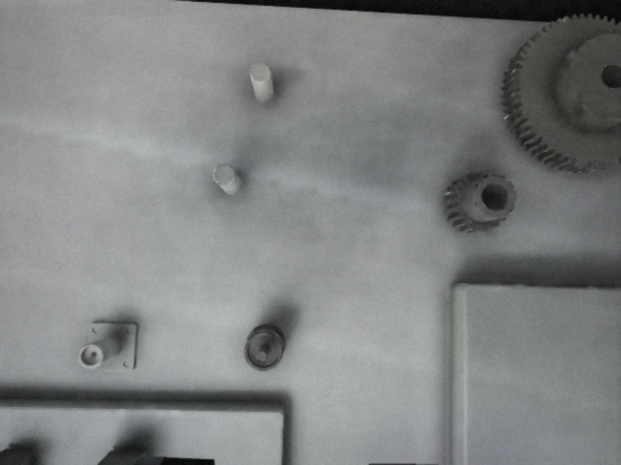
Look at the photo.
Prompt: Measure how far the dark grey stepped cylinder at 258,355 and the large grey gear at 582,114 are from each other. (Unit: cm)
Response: 14.6 cm.

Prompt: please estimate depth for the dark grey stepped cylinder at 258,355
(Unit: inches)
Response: 5.1 in.

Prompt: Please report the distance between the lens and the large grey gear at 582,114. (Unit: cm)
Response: 14.6 cm.

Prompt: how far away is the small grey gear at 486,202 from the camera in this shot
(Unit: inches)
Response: 6.1 in.

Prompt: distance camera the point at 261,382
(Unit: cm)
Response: 15.0 cm.

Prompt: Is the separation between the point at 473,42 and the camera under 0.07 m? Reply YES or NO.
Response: NO.

